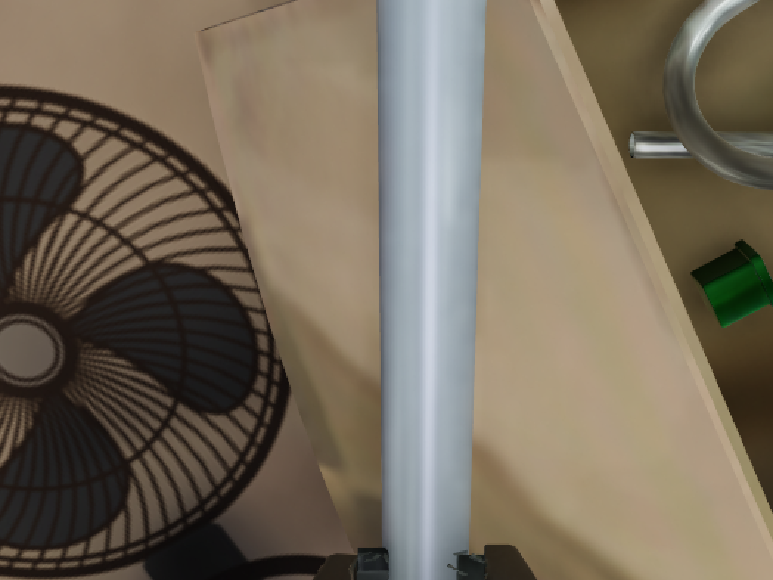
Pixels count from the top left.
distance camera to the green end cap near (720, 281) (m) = 0.273
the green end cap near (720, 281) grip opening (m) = 0.017
